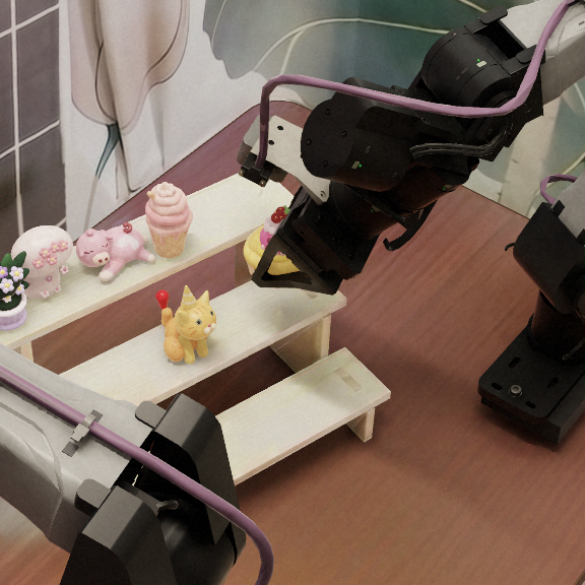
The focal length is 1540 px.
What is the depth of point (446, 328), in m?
1.47
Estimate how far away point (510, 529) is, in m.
1.31
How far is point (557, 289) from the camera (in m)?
1.29
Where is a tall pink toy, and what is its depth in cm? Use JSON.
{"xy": [159, 214], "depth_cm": 123.1}
